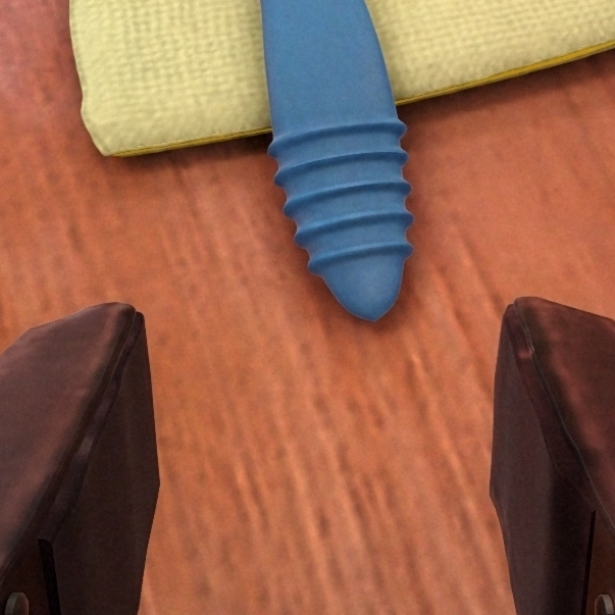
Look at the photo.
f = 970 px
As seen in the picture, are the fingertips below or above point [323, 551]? In the picture, the fingertips are above point [323, 551].
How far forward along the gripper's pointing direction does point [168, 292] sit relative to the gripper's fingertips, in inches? 2.6 in ahead.
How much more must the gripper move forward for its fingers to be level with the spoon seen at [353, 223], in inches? 2.2 in in the pointing direction.
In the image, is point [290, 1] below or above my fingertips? Point [290, 1] appears above the fingertips in the image.
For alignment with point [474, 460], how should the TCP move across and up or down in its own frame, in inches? The in-plane displacement from the gripper axis to point [474, 460] amounts to 0.9 in right and 1.4 in down.
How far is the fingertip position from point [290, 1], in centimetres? About 9.1 cm.
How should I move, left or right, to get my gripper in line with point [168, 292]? Easy: left.
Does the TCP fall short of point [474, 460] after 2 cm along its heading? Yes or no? yes
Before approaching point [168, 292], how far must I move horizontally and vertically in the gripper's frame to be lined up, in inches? The in-plane displacement from the gripper axis to point [168, 292] amounts to 1.2 in left and 0.6 in down.
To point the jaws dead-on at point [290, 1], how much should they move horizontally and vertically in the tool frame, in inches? Move the gripper 0.3 in left and 1.3 in up.
